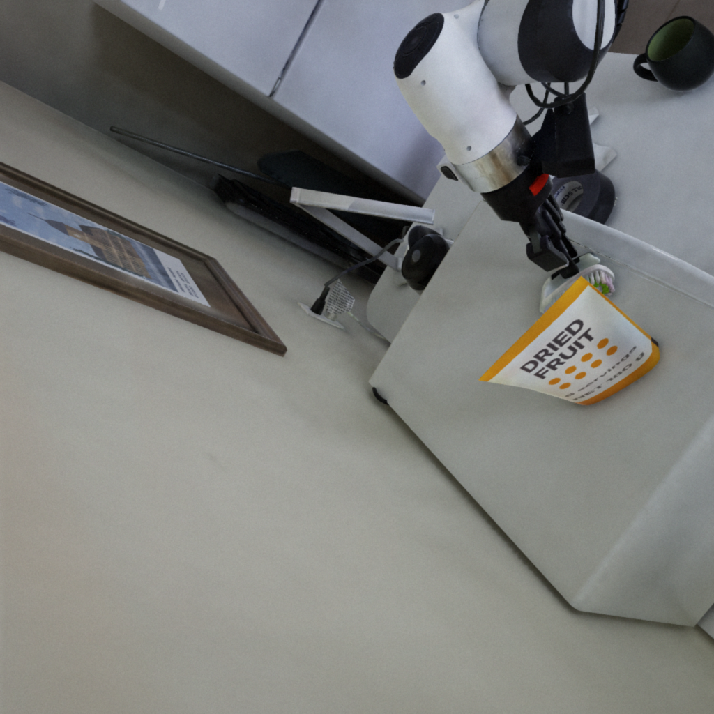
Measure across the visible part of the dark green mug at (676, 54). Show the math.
True size ≈ 12.7 cm
Edges: (651, 36), (710, 78)
Size in the image = √((710 − 651)² + (78 − 36)²) = 72 px
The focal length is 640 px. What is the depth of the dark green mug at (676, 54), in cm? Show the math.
Depth = focal length × true size ÷ size in the image = 640 × 12.7 ÷ 72 = 112.9 cm
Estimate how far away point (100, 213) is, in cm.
122.1
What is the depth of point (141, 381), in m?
0.664
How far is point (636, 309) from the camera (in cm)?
76.4
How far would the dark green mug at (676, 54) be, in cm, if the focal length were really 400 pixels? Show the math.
Depth = focal length × true size ÷ size in the image = 400 × 12.7 ÷ 72 = 70.6 cm
